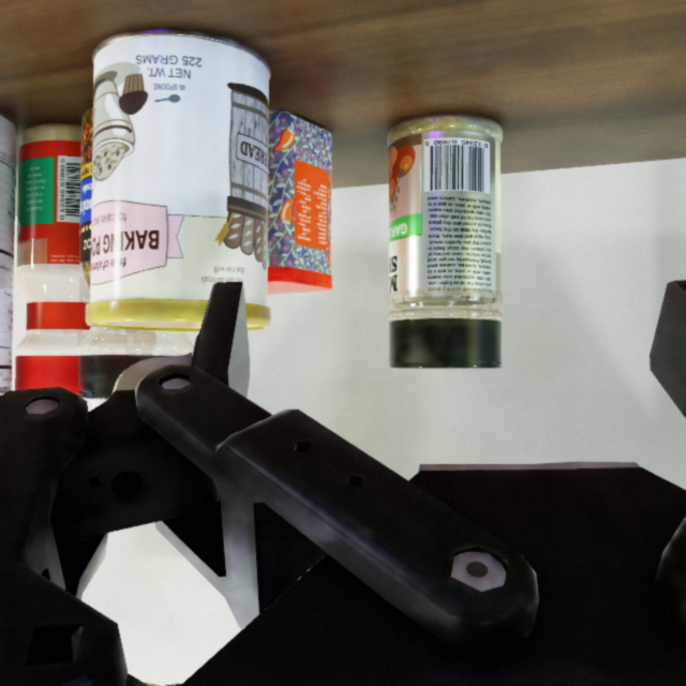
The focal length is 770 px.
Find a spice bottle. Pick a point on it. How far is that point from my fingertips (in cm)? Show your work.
Where the fingertips would meet: at (444, 298), depth ~ 17.3 cm
Spice bottle: at (445, 189), depth ~ 34.8 cm
Ahead = object depth - fingertip depth = 34.8 - 17.3 = 17.5 cm
Right of the fingertips ~ 2.4 cm
Down from the fingertips ~ -6.0 cm
Straight-line distance = sqrt(ahead**2 + right**2 + down**2) = sqrt(17.5**2 + 2.4**2 + (-6.0)**2) = 18.7 cm
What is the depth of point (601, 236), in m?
0.54
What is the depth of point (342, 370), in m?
0.61
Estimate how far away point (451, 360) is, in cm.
34.5
